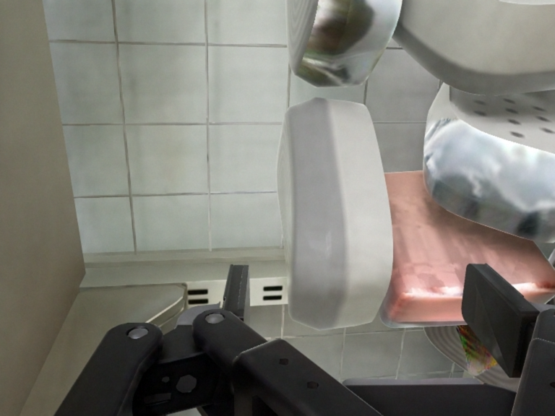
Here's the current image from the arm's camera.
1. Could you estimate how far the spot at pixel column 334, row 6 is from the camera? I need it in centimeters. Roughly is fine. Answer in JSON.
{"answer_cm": 22}
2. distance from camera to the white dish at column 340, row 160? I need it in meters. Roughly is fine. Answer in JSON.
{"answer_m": 0.23}
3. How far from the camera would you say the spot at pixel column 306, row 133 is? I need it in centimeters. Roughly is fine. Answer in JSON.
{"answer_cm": 24}
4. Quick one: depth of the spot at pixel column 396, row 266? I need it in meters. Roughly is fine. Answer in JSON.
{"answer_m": 0.24}
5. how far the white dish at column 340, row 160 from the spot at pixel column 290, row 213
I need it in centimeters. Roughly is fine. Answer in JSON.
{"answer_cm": 4}
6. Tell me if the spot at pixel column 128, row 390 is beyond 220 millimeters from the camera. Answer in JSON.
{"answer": false}
